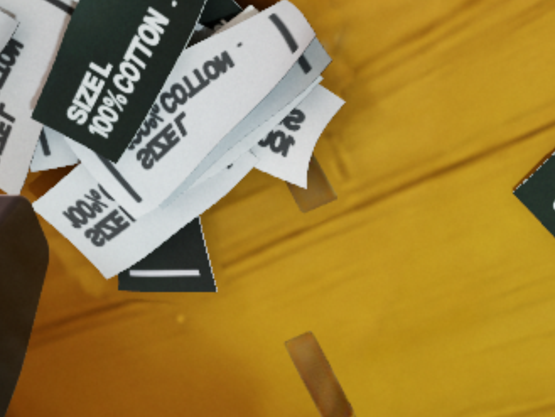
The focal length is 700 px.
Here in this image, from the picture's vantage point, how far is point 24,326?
8.7cm

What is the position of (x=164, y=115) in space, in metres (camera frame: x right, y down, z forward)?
(-0.040, -0.034, 0.262)

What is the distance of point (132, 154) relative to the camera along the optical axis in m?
0.271

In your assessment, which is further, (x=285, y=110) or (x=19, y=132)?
(x=19, y=132)

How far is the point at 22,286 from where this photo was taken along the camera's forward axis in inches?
3.39

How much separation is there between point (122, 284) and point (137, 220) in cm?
3.5

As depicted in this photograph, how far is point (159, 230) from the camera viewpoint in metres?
0.293

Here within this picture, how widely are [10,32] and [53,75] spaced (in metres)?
0.025

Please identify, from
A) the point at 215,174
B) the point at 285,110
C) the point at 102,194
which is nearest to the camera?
the point at 285,110

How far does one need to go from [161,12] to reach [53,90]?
53 millimetres

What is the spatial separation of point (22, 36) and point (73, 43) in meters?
0.029

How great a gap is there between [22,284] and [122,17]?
19.5 cm

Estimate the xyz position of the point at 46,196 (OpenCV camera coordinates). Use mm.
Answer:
(-92, -5, 300)

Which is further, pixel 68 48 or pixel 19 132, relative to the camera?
pixel 19 132

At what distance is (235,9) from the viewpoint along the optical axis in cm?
25.2

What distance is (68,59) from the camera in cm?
27.3

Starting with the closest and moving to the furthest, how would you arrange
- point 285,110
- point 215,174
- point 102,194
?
point 285,110
point 215,174
point 102,194

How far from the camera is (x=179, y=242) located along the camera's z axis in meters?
0.297

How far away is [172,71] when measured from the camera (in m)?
0.257

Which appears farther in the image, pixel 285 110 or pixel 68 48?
pixel 68 48

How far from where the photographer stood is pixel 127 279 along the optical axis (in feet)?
1.022

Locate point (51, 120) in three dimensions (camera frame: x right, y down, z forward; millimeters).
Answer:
(-84, -33, 278)

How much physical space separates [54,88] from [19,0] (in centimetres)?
4.0
